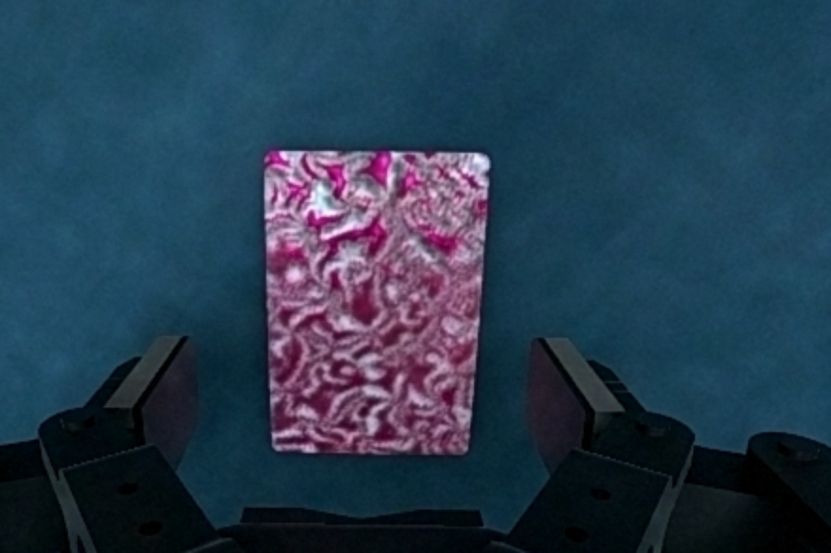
- Can you tell me the distance from the gripper's fingers to the pink marbled card?
(A) 139 mm
(B) 30 mm
(C) 65 mm
- B
- fingers -> the point at 293,210: lateral, vertical, depth?
(A) left: 17 mm, then down: 32 mm, then forward: 27 mm
(B) left: 17 mm, then up: 32 mm, then forward: 27 mm
- B
- Need to know: does aligning with the point at 412,229 require a leftward move of the jaws?
(A) No
(B) Yes
- A
- What is the full left/right, up/down, forward/back move of the jaws toward the point at 442,195?
(A) right: 20 mm, then up: 36 mm, then forward: 29 mm
(B) right: 20 mm, then down: 36 mm, then forward: 29 mm
- A
